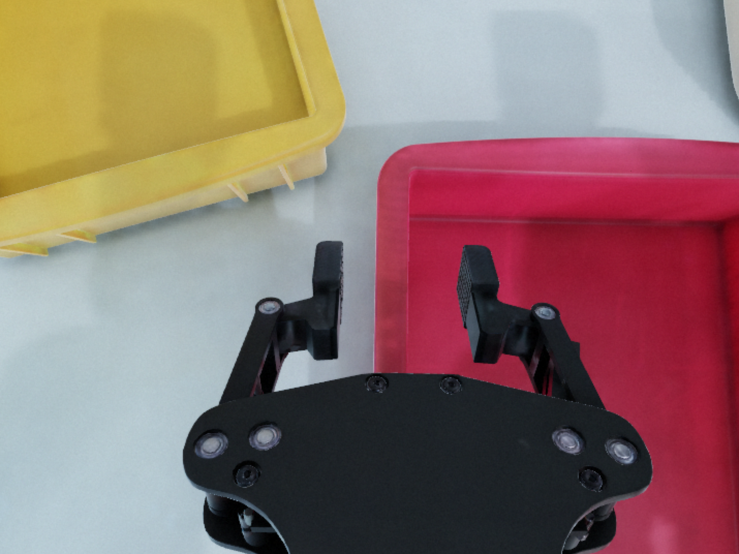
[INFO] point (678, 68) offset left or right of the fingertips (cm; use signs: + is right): 14.9
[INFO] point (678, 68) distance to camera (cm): 27.5
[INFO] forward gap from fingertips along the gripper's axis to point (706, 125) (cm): 12.8
